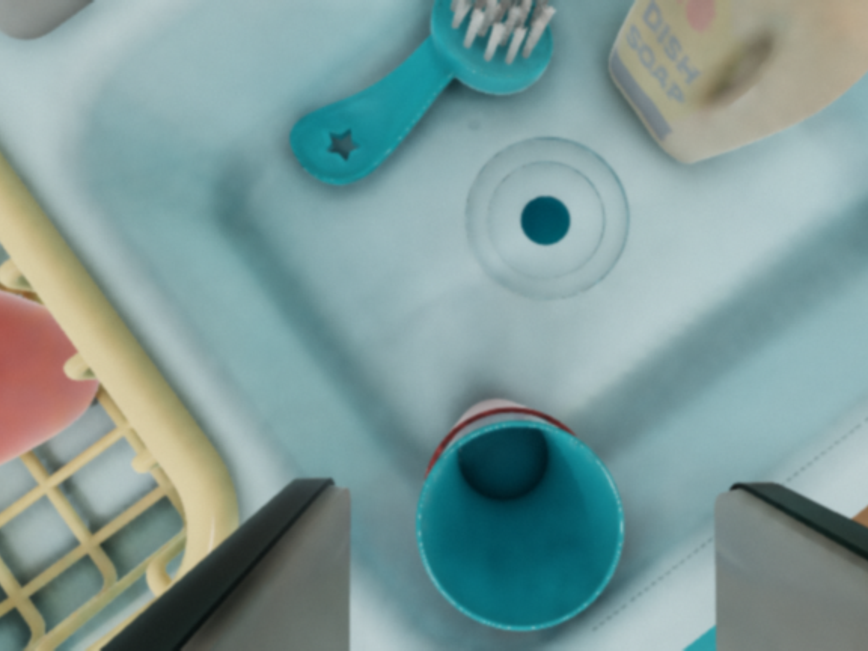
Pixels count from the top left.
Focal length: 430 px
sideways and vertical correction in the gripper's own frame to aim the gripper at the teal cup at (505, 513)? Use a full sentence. The gripper should go 0.1 in to the right and 0.7 in down.
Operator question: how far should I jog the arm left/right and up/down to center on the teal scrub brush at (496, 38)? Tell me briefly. Jog 0.0 in to the left and 4.9 in up.
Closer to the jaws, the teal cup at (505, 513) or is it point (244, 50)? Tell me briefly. It's the teal cup at (505, 513).
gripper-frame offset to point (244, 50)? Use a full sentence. It's 2.8 in to the left, 4.5 in up and 2.2 in forward.
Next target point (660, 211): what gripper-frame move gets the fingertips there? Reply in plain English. 2.4 in to the right, 3.2 in up and 3.7 in forward in the hand's frame.
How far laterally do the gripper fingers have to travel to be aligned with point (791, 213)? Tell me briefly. From here, 4.3 in to the right.
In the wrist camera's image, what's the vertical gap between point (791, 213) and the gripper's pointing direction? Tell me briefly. Target offset 3.1 in up.
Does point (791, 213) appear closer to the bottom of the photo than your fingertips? No.
